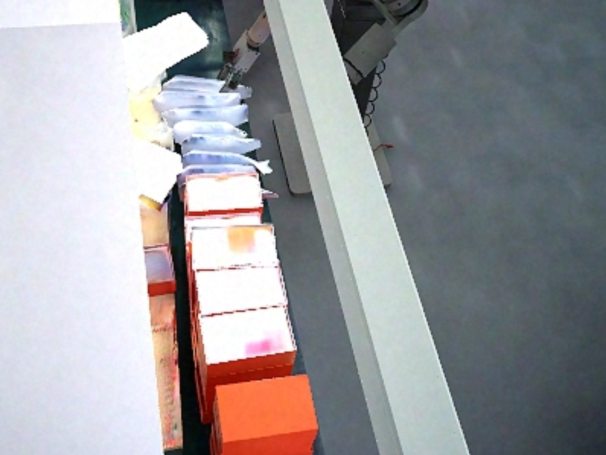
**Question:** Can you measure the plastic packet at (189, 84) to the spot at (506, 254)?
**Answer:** 1.47m

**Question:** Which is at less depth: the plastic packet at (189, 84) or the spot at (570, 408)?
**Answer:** the plastic packet at (189, 84)

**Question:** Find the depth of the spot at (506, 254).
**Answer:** 3.15m

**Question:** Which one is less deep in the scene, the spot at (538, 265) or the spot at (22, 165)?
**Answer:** the spot at (22, 165)

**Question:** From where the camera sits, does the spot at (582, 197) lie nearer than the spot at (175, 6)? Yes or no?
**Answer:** no

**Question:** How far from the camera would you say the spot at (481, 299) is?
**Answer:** 3.03m

